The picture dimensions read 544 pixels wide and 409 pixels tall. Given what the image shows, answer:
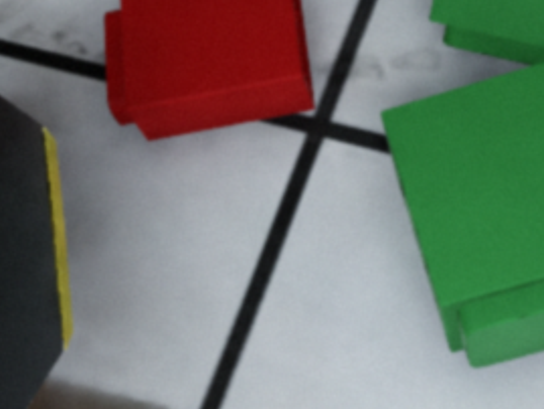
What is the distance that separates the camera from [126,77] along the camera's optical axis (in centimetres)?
23.2

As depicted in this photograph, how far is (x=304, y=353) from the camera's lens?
218 mm

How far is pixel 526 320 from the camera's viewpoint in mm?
185

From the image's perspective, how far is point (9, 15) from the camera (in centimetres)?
26.5

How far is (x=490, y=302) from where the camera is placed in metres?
0.184

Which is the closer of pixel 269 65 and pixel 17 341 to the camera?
pixel 17 341

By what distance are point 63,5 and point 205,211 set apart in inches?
2.68

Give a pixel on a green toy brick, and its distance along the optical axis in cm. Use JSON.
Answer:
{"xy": [486, 235], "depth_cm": 18.6}

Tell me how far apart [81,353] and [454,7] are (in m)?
0.105

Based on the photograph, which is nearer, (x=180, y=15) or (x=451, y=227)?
(x=451, y=227)

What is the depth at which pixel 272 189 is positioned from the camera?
0.233 meters

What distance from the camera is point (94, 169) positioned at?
9.60 inches

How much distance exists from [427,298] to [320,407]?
3.0 centimetres

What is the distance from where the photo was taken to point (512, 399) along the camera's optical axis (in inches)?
8.13

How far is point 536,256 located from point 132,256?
0.090 m

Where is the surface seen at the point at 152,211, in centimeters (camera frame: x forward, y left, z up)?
(23.7, 2.6, -0.2)

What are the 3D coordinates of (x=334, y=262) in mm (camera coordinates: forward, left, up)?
(224, -13, -12)
